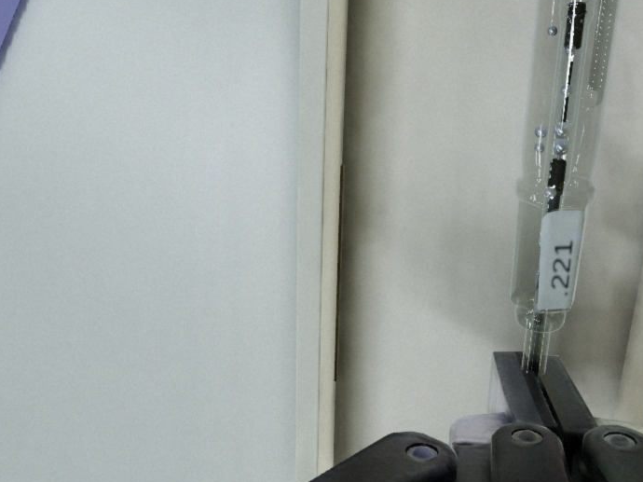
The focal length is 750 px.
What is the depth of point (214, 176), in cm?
19.1
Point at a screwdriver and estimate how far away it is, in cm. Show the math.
Location: (554, 207)
Opposite edges: (522, 139), (599, 149)
Size in the image = √((599 − 522)² + (149 − 139)²) = 78 px
Physical size ≈ 1.4 cm
Distance = focal length × physical size ÷ size in the image = 750 × 1.4 ÷ 78 = 13.5 cm
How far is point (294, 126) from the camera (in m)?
0.186
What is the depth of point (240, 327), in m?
0.206
